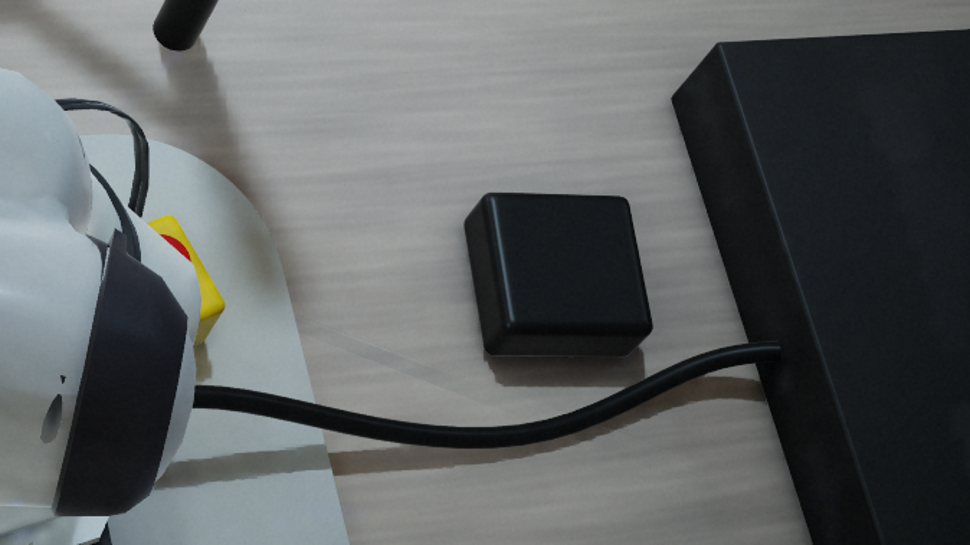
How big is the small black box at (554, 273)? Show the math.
Real size ≈ 12.7 cm
Opposite edges: (472, 273), (643, 273)
Apparent size = 643 − 472 = 171 px
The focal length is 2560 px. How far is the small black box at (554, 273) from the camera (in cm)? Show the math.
Distance = focal length × real size / apparent size = 2560 × 12.7 / 171 = 190.1 cm
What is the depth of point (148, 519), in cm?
172.1
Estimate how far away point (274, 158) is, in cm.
189.4
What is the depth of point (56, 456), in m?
0.99
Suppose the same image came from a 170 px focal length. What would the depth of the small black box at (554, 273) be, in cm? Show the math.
Distance = focal length × real size / apparent size = 170 × 12.7 / 171 = 12.6 cm
